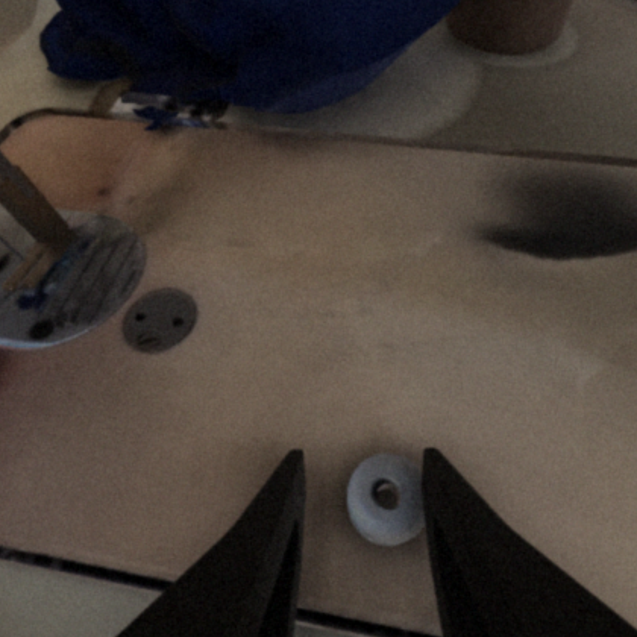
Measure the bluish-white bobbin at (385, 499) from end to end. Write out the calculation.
Physical size: about 1.9 cm
Edges: (347, 499), (423, 499)
Size in pixels = 423 - 347 = 76 px
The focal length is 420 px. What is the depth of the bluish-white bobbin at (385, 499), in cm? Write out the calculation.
Distance = focal length * physical size / size in pixels = 420 * 1.9 / 76 = 10.5 cm
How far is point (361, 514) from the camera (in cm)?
10.3
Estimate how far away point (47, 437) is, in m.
0.12
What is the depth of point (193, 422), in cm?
12.7
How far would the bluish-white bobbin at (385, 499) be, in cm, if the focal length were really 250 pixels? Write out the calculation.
Distance = focal length * physical size / size in pixels = 250 * 1.9 / 76 = 6.2 cm
